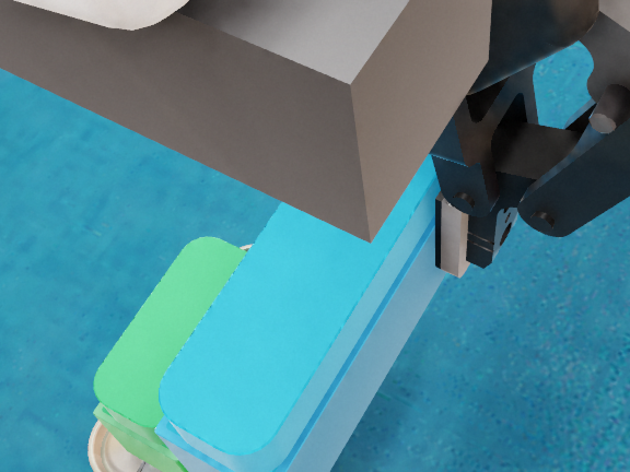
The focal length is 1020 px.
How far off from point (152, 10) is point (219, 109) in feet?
0.061

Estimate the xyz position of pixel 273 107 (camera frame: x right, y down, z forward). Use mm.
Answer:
(-3, -11, 86)

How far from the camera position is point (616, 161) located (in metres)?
0.180

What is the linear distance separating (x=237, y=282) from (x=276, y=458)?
0.126 ft

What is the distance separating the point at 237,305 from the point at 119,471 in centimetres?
13.4

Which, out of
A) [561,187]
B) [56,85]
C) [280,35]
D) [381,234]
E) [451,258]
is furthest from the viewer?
[451,258]

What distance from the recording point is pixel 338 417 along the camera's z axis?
23.7 centimetres

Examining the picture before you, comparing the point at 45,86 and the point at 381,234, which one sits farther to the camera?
the point at 381,234

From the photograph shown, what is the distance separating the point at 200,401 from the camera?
210 millimetres

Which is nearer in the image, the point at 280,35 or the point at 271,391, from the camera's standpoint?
the point at 280,35

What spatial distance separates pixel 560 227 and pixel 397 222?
36mm

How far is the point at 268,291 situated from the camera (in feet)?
0.723

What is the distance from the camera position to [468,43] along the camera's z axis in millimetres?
99

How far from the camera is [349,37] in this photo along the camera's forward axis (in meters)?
0.079

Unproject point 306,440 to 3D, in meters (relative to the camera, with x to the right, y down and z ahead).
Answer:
(-0.002, 0.044, 0.222)

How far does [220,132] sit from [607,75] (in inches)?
3.92

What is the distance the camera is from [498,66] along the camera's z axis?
178mm

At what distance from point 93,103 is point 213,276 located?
191mm

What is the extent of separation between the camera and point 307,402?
21.5cm

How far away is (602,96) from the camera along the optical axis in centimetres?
17.5

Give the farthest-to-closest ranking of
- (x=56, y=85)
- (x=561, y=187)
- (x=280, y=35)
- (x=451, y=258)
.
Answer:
1. (x=451, y=258)
2. (x=561, y=187)
3. (x=56, y=85)
4. (x=280, y=35)

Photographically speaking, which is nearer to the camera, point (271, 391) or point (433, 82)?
point (433, 82)

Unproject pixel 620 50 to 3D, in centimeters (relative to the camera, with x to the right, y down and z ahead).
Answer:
(5.0, -3.1, 16.8)
